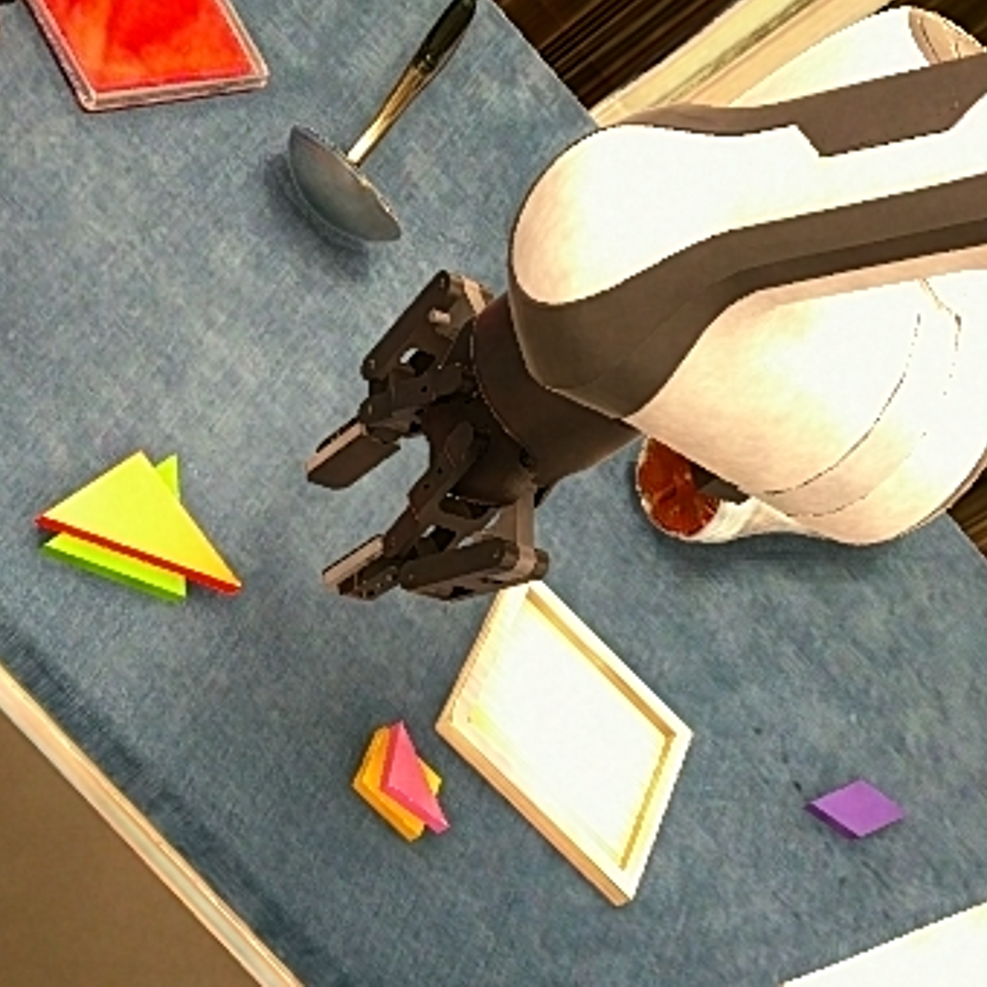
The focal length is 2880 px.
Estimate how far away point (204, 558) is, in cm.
116.6
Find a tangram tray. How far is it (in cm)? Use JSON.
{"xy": [611, 747], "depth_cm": 130.8}
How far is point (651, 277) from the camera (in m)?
0.874
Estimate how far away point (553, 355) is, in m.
0.903
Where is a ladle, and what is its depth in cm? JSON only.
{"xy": [358, 213], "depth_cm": 131.0}
